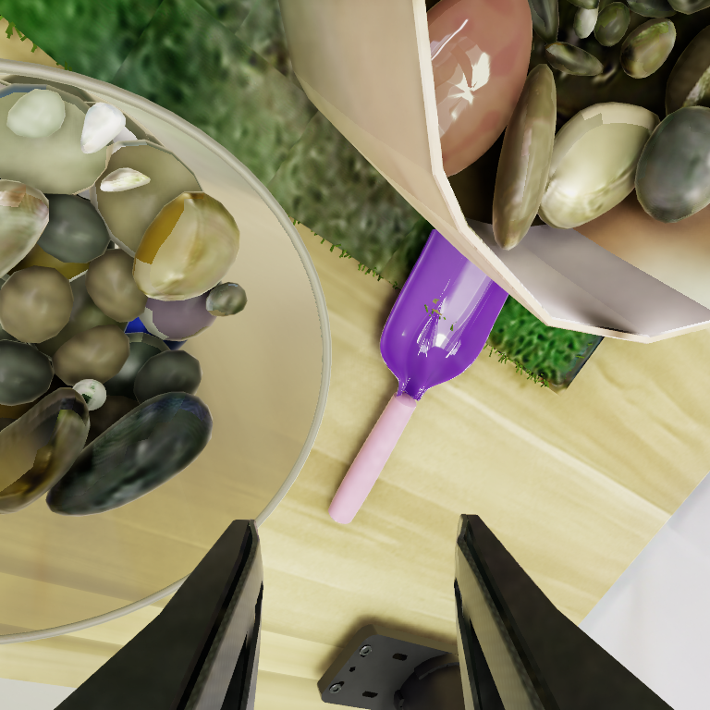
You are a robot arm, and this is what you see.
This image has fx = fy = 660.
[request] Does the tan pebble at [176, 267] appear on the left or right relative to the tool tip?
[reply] Should be left.
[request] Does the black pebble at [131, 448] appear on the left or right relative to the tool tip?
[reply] Should be left.
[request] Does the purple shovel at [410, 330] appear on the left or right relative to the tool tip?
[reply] Should be right.
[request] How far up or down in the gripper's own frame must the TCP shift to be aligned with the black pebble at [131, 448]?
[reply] It's 5.0 cm down in the gripper's frame.
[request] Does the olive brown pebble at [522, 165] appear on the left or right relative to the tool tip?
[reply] Should be right.
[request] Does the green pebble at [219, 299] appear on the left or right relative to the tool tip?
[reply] Should be left.
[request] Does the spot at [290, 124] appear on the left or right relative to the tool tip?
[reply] Should be left.
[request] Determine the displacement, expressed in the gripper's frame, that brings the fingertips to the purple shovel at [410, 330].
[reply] Shift 3.3 cm right, 9.0 cm down and 25.8 cm forward.
